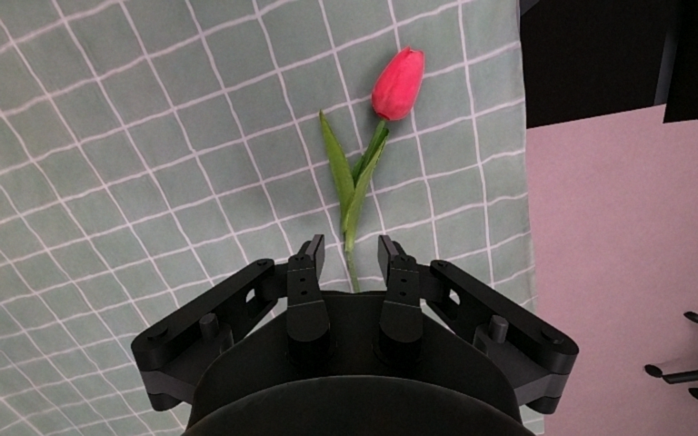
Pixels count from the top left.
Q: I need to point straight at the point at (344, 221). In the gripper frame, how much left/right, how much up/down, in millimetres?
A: To center the point at (344, 221) on the tool axis, the gripper moves 6 millimetres left and 13 millimetres up.
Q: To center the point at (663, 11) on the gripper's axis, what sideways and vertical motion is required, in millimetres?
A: The gripper should go 234 millimetres right and 172 millimetres up.
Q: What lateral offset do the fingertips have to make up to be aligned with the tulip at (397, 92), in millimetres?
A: Best guess: 31 millimetres right.
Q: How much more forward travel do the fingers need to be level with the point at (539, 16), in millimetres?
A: 157 millimetres or so.
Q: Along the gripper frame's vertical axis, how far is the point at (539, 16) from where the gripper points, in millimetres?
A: The gripper's vertical error to the point at (539, 16), expressed in its own frame, is 228 millimetres up.
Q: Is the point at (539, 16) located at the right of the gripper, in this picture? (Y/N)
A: Y
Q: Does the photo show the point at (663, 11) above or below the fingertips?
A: The point at (663, 11) appears above the fingertips in the photo.
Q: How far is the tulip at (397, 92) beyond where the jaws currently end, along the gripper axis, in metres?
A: Roughly 0.013 metres.
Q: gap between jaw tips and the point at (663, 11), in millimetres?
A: Something like 295 millimetres.
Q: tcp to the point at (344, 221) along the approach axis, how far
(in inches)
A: 1.2 inches from the fingertips.
